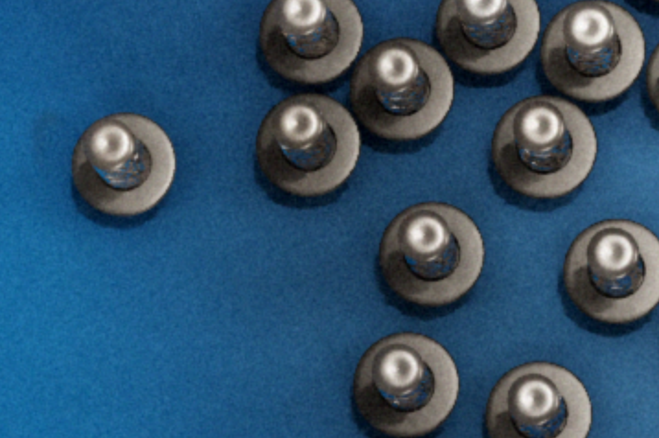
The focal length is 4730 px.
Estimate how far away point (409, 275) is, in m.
1.467
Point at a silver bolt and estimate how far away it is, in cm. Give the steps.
Location: (483, 30)
Endpoints: (460, 19), (509, 3)
Size in the image = √((509 − 460)² + (19 − 3)²) = 52 px
Physical size ≈ 1.6 cm
Depth = focal length × physical size / size in the image = 4730 × 1.6 / 52 = 145.5 cm
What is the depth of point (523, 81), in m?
1.488
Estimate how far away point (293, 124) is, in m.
1.443
